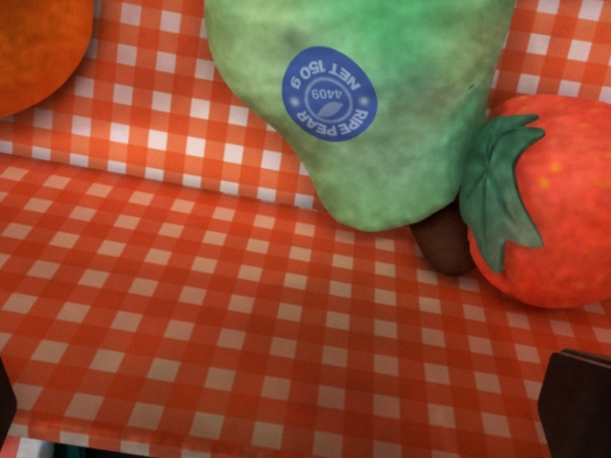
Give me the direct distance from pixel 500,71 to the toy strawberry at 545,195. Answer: 53 mm
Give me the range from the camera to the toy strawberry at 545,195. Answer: 153 mm
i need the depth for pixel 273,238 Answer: 189 mm
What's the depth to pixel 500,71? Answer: 194 mm
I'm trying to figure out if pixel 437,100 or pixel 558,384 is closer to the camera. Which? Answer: pixel 558,384
